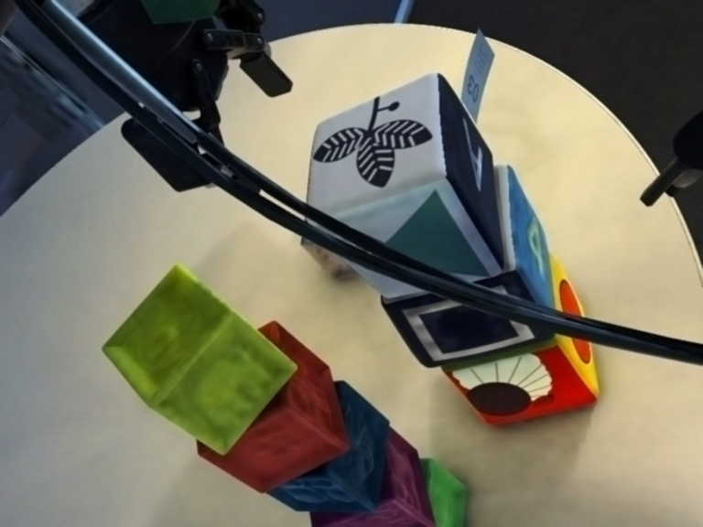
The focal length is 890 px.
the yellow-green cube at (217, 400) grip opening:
75 mm.
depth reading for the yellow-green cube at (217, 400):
399 mm.
